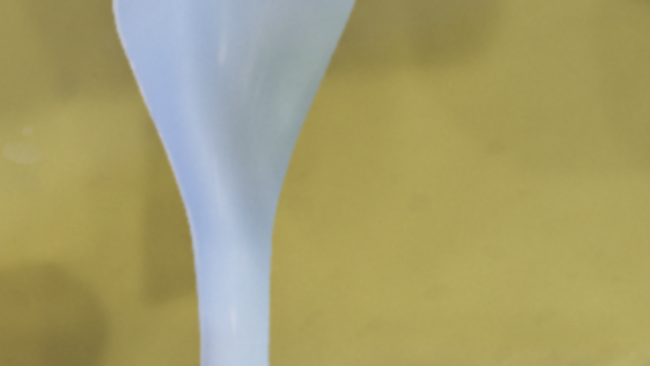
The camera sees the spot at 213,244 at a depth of 20 cm.
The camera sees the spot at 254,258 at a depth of 20 cm.
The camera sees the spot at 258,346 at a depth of 20 cm.
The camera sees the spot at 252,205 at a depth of 19 cm.
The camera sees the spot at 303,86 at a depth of 19 cm.
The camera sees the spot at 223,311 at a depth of 20 cm.
